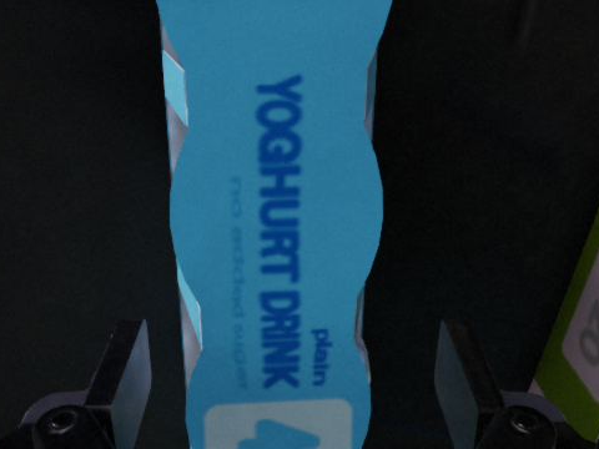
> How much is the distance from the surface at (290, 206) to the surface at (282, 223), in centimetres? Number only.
0.5
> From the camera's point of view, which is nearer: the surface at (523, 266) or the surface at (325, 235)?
surface at (325, 235)
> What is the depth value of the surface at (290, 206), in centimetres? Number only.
16.4
